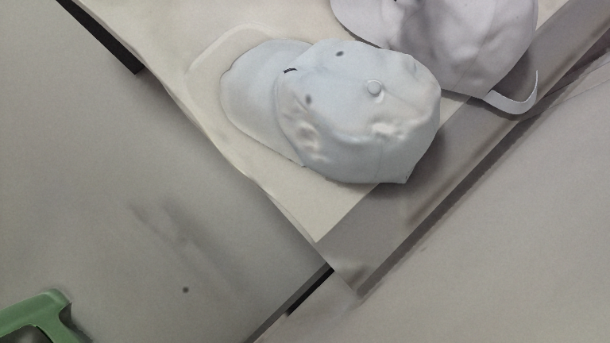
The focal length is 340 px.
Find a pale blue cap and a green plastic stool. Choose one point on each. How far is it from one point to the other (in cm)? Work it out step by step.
Pale blue cap: pixel (267, 94), depth: about 42.4 cm
Green plastic stool: pixel (12, 316), depth: about 73.8 cm
Offset in the image plane: about 72.0 cm
Depth offset = 73.8 - 42.4 = 31.4 cm
Distance = sqrt(offset in the image plane^2 + depth offset^2) = sqrt(72.0^2 + 31.4^2) = 78.5 cm
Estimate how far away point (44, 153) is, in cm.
95.1
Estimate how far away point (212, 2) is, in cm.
49.1
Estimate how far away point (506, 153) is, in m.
0.491
